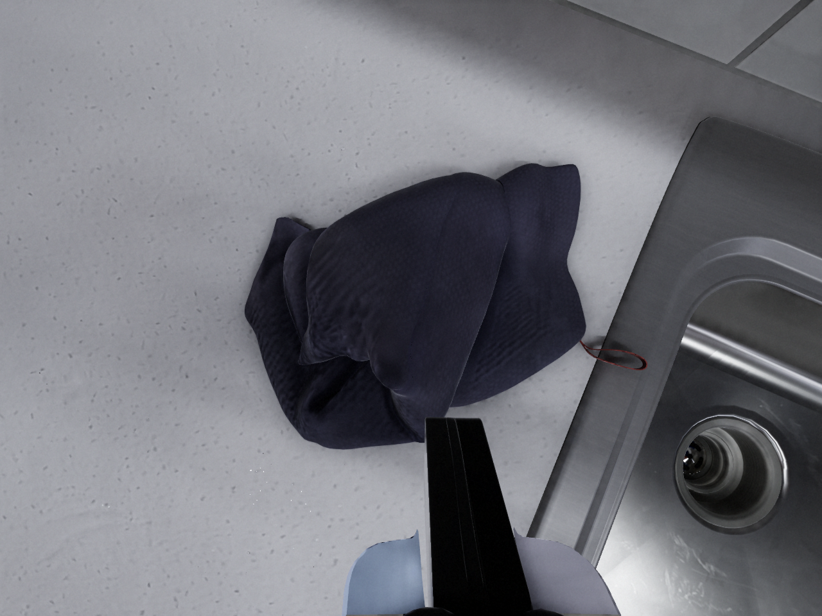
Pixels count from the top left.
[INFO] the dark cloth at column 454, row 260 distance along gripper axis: 12.5 cm
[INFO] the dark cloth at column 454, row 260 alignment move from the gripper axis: Right 1.5 cm / up 1.2 cm
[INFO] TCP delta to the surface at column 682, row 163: Right 18.1 cm / up 6.0 cm / forward 20.7 cm
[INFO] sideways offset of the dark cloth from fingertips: Right 1.5 cm
